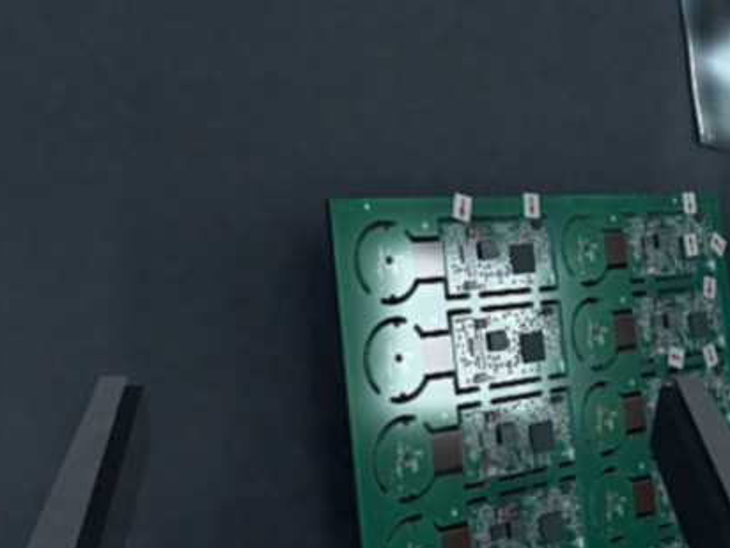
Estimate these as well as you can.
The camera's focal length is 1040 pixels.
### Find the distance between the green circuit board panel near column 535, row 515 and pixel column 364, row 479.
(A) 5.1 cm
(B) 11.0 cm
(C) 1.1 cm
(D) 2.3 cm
A

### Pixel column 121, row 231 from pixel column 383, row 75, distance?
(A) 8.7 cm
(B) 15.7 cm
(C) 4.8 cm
A

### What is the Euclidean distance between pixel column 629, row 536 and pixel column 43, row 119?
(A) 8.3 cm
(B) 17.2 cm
B

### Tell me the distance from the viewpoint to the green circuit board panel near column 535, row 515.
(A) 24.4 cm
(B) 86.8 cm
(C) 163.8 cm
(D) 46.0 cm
A

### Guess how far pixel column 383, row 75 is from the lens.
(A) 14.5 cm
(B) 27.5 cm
B

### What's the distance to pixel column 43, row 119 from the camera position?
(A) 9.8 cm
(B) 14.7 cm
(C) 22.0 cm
C

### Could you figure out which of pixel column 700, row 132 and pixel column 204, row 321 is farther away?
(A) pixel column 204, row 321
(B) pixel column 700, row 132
B

